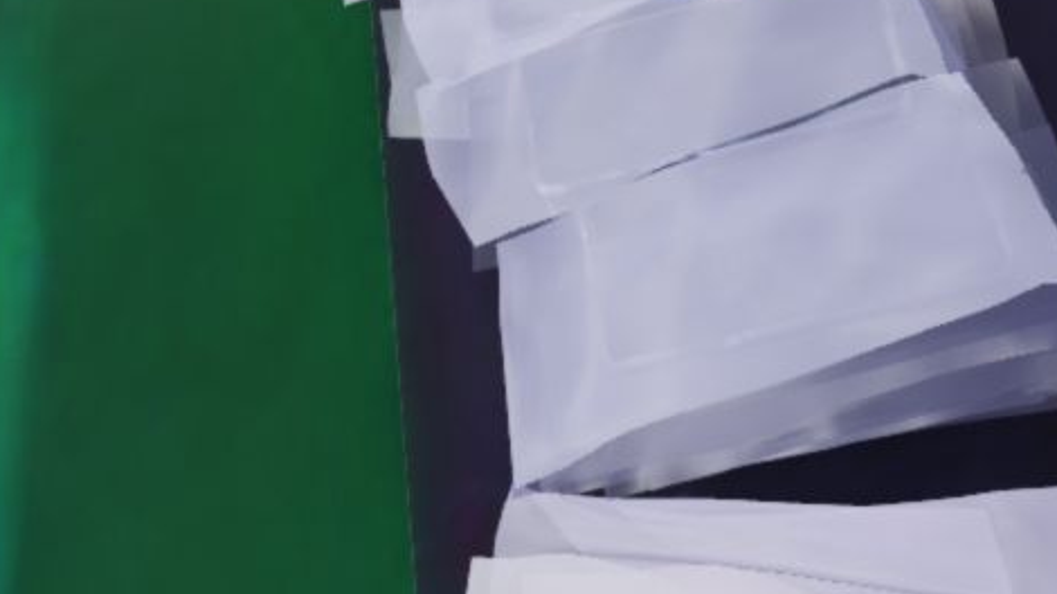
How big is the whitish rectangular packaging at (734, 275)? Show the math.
Actual span ~ 18.1 cm
Opposite edges: (504, 359), (1020, 172)
Span in pixels = sqrt((1020 - 504)**2 + (359 - 172)**2) = 549 px
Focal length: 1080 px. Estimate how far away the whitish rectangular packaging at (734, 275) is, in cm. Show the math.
Distance from the camera = focal length * actual span / span in pixels = 1080 * 18.1 / 549 = 35.6 cm
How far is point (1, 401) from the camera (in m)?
0.62
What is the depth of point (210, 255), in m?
0.62
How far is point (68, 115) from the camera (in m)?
0.70
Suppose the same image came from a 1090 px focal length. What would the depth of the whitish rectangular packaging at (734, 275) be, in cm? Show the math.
Distance from the camera = focal length * actual span / span in pixels = 1090 * 18.1 / 549 = 35.9 cm
